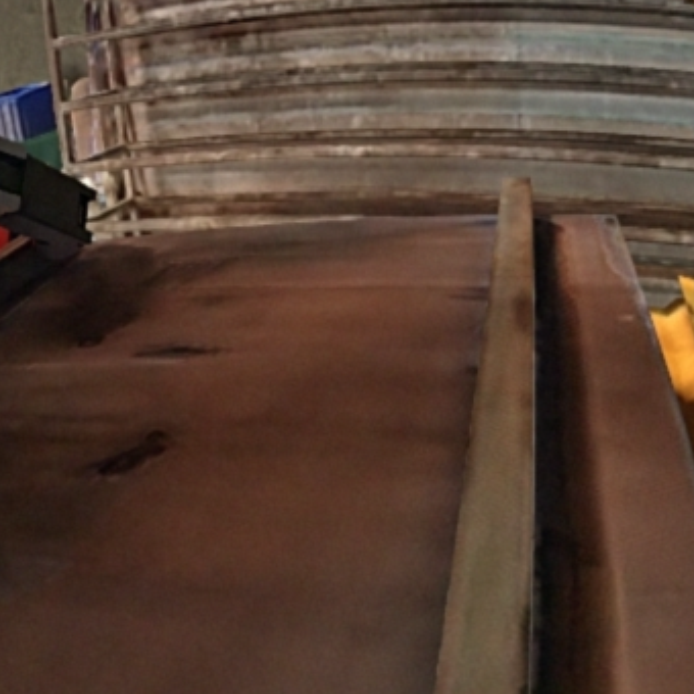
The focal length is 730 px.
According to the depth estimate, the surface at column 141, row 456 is 11.8 in from the camera.
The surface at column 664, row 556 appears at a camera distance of 8.1 in.
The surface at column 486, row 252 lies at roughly 18.1 in from the camera.
